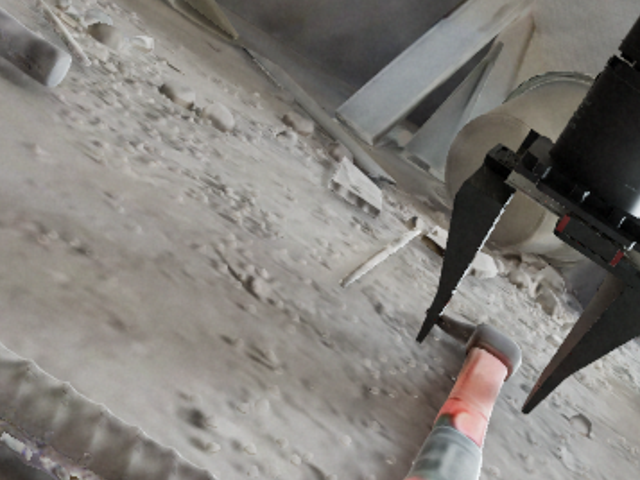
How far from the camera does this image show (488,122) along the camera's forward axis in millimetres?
929

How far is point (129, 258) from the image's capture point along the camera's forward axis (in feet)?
1.11

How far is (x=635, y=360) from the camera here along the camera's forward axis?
2.591ft

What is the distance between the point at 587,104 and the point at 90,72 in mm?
336

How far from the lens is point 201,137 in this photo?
594 millimetres

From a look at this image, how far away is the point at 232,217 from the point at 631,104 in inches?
8.41

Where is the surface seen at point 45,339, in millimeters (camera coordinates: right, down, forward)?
(-76, 29, 251)

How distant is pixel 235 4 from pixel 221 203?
1.30m

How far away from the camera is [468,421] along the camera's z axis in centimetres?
32.6

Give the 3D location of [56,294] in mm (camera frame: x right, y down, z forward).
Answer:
(-81, 18, 279)

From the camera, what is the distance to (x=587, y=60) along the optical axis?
123.6 centimetres

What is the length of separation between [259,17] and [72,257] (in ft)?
4.82

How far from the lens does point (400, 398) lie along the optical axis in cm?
35.5

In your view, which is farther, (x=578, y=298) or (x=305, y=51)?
(x=305, y=51)

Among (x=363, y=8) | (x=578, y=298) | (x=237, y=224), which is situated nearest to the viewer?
(x=237, y=224)

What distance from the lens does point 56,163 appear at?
15.33 inches
